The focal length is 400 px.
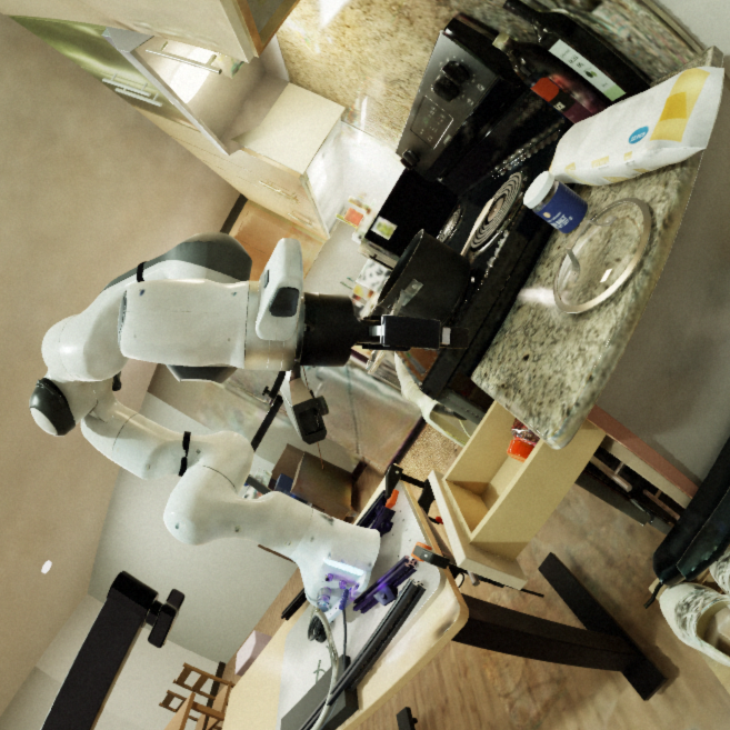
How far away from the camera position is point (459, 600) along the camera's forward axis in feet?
1.618

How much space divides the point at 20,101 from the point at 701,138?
1.751 metres

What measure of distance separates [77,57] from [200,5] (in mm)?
825

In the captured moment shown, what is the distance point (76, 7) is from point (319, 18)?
1.897 ft

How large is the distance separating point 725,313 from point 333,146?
5.143 feet

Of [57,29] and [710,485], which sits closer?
[710,485]

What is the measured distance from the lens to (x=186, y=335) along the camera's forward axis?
32.7 cm

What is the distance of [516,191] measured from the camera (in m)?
0.678

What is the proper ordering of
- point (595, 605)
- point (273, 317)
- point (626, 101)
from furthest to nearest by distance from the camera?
point (595, 605), point (626, 101), point (273, 317)

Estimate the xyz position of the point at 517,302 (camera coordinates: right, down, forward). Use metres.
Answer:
(0.247, -0.101, 0.614)

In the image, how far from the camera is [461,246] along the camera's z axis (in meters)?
0.941

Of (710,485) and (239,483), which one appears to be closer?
(710,485)

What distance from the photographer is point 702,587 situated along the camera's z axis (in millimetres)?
362

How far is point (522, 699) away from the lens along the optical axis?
2.990 feet

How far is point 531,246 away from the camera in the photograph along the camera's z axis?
2.031 ft

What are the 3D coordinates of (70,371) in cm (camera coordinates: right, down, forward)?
(-44.0, 0.9, 48.7)

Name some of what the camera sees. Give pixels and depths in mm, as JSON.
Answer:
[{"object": "dark bottle", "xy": [608, 73], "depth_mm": 417}, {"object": "white plastic package", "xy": [682, 100], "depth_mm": 275}, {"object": "glass pot lid", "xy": [607, 262], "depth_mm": 387}, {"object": "pale shoe", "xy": [716, 620], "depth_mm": 318}, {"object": "blue jar", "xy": [573, 210], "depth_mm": 508}, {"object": "black pot", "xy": [409, 291], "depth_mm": 686}]

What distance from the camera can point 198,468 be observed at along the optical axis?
66.4cm
